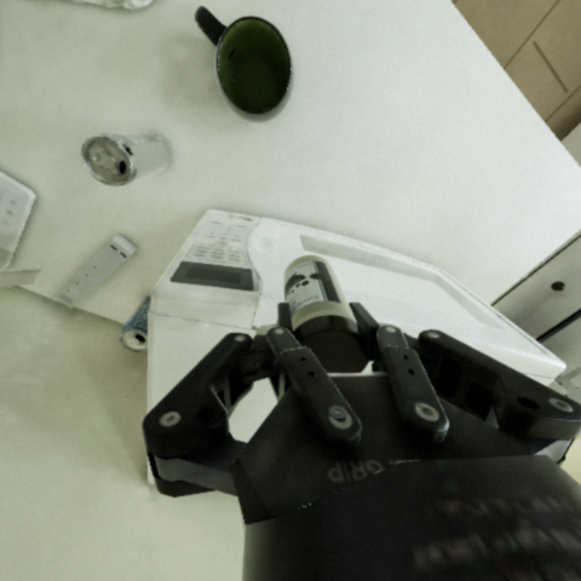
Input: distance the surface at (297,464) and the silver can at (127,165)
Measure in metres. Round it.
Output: Approximately 0.37 metres
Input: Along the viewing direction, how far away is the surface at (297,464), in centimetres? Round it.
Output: Approximately 6 centimetres
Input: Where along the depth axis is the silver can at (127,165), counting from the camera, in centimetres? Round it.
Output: Approximately 32 centimetres
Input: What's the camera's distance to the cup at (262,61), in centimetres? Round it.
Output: Approximately 39 centimetres
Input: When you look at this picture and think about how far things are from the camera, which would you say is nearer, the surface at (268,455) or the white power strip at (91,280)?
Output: The surface at (268,455)
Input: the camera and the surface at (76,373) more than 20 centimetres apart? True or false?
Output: True
